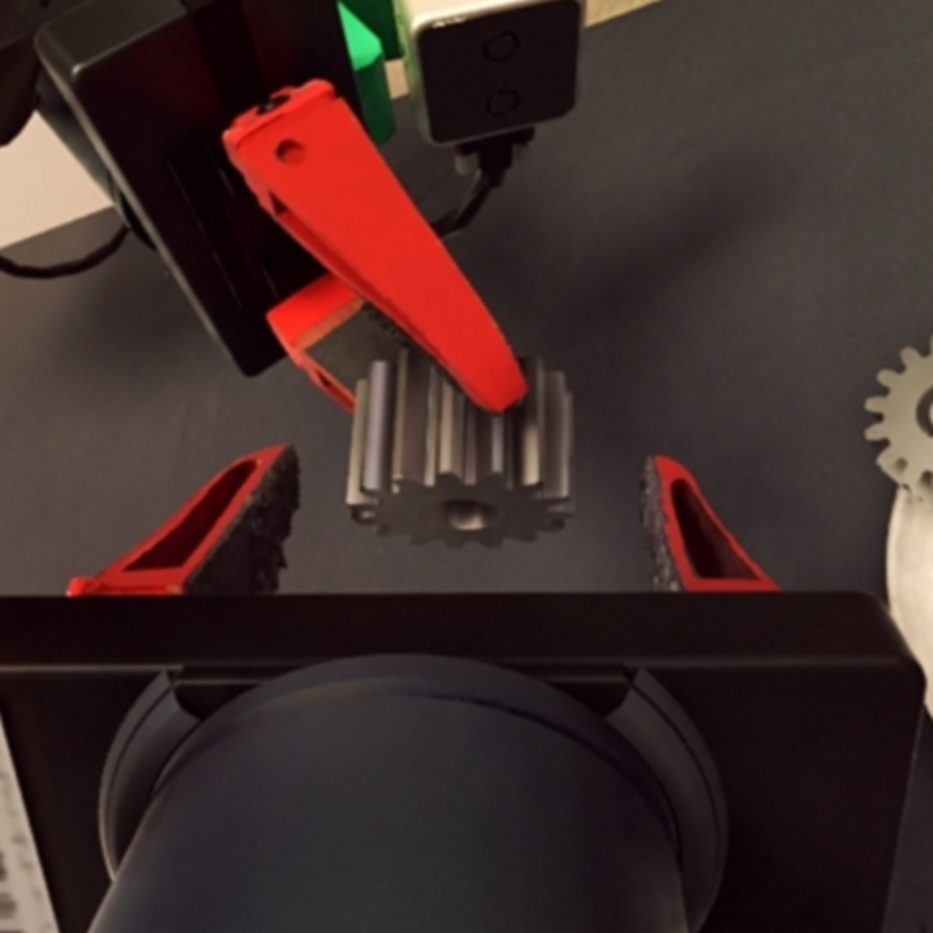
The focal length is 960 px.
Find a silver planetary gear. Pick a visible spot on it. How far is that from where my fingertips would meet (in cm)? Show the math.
Where the fingertips would meet: pixel (469, 454), depth ≈ 19.2 cm
Silver planetary gear: pixel (520, 468), depth ≈ 16.8 cm
Forward = object depth − fingertip depth = 16.8 − 19.2 = -2.4 cm
Right of the fingertips ≈ 1.0 cm
Down from the fingertips ≈ 0.1 cm
Straight-line distance = √(forward² + right² + down²) = √((-2.4)² + 1.0² + 0.1²) = 2.6 cm
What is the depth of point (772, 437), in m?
0.299
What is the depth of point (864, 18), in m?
0.336
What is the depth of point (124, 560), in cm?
13.8
